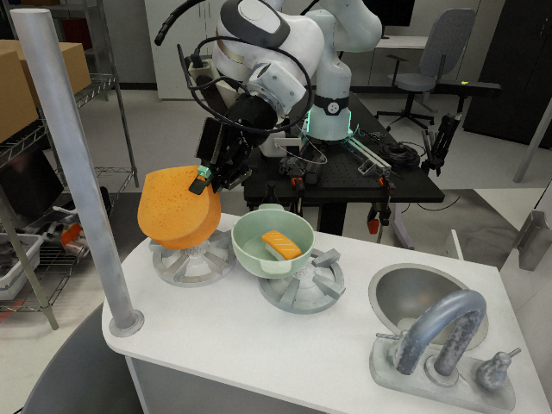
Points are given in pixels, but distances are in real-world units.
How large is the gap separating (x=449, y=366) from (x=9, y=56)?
160.9 cm

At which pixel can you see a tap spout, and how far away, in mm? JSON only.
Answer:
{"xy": [468, 300], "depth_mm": 301}

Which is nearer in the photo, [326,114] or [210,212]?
[210,212]

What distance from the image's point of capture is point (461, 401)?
1.247 feet

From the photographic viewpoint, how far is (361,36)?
3.304 ft

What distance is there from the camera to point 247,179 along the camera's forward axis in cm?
107.5

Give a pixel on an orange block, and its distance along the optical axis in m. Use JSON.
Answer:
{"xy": [172, 209], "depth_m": 0.492}

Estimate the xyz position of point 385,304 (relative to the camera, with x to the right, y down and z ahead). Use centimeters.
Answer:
(17.7, 15.6, 56.1)

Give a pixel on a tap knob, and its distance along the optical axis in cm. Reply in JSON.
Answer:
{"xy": [498, 376], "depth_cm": 37.1}

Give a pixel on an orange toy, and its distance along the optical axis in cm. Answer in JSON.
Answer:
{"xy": [279, 245], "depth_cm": 49.4}

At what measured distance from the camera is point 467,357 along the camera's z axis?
16.51 inches

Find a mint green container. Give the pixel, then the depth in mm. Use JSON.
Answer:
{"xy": [247, 235], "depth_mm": 539}

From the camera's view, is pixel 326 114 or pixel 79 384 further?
pixel 326 114

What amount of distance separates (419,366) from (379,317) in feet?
0.274

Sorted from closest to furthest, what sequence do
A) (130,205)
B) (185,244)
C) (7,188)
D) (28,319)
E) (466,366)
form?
(466,366) → (185,244) → (28,319) → (7,188) → (130,205)

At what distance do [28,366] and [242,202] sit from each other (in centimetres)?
140.1

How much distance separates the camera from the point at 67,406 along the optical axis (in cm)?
50.5

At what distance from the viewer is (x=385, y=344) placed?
0.430 m

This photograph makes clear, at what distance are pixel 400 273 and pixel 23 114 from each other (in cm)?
146.9

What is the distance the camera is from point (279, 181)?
3.523ft

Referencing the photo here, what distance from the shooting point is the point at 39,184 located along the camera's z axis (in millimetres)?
1869

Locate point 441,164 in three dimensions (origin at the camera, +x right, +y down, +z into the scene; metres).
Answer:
(0.523, -0.135, 1.104)
